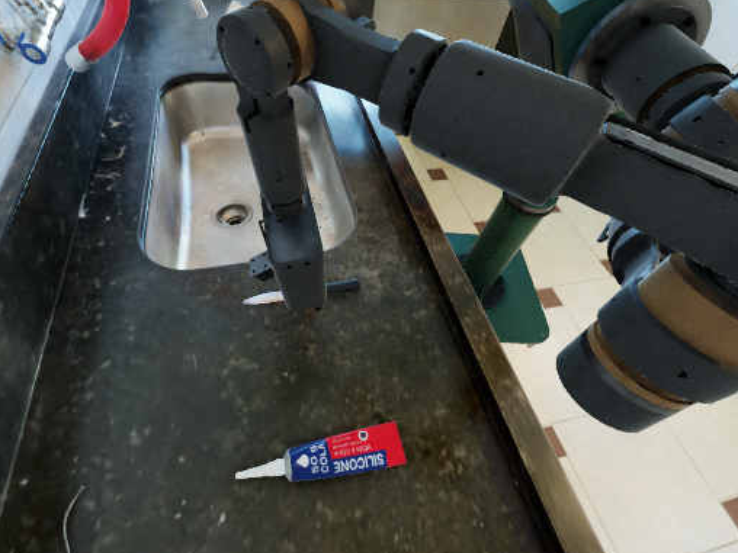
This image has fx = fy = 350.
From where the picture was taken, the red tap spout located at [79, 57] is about 39.3 cm away.
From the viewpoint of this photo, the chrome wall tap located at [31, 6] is 39.3 cm away.
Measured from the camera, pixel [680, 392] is 19.5 cm away.
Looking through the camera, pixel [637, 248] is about 28.8 cm away.
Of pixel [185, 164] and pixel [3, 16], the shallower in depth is pixel [3, 16].
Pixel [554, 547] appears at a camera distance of 34.3 cm.
